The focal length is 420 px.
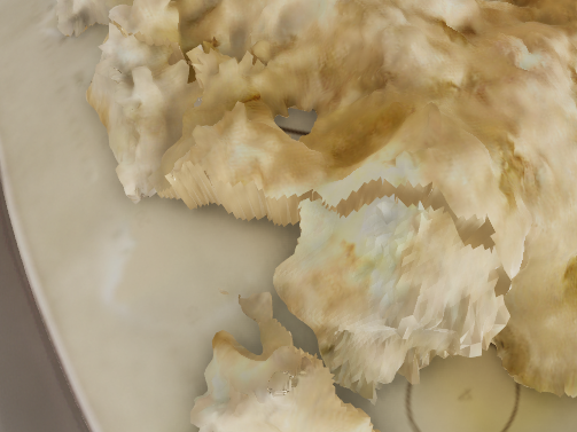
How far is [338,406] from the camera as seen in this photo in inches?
4.11

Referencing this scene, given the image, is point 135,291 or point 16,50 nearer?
point 135,291

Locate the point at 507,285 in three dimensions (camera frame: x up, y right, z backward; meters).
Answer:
(-0.018, 0.061, -0.105)

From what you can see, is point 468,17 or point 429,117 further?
point 468,17

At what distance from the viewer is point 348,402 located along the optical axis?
0.437 feet

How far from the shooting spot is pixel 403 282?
0.102 metres

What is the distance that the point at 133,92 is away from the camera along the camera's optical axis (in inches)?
6.17

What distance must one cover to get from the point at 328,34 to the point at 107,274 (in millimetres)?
131

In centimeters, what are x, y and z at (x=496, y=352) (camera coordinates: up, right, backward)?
(-4.8, 7.6, -13.5)

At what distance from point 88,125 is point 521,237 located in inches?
7.38

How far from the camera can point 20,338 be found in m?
0.151

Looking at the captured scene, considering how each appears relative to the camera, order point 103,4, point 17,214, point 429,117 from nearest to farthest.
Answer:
point 429,117, point 17,214, point 103,4

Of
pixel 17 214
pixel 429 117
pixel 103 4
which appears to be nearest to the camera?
pixel 429 117

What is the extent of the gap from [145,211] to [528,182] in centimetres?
14.3

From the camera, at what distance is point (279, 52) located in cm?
17.3

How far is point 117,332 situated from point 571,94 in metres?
0.191

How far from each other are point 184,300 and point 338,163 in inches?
2.97

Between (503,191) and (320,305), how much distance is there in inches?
2.56

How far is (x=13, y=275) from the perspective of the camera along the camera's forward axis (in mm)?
162

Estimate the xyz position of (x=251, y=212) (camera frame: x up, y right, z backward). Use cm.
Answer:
(0.1, -1.4, -15.5)

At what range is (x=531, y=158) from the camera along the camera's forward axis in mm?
118

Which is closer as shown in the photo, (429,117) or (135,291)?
(429,117)

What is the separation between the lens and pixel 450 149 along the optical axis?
0.345 feet
